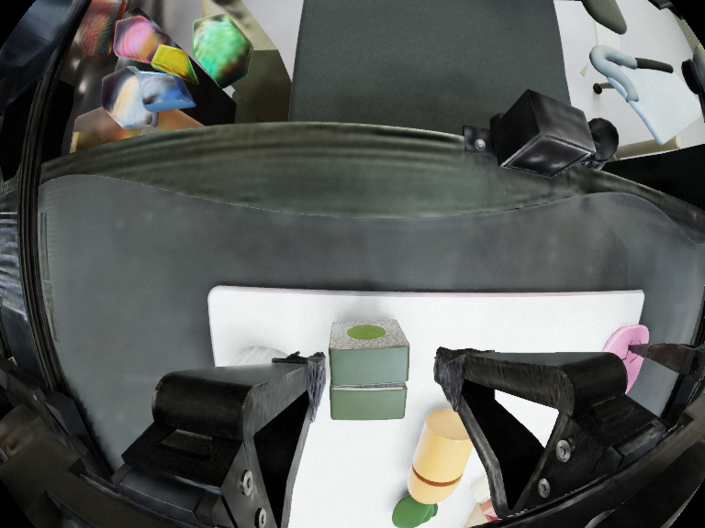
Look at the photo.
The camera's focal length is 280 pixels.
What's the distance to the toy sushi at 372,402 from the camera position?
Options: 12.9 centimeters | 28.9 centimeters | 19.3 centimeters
12.9 centimeters
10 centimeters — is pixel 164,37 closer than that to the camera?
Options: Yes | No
No
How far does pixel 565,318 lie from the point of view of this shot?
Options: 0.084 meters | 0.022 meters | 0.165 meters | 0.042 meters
0.165 meters
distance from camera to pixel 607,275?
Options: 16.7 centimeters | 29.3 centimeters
16.7 centimeters
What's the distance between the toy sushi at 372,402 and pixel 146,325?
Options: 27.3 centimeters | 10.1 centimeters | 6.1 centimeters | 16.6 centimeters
16.6 centimeters
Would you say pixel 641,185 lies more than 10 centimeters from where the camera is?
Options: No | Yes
Yes
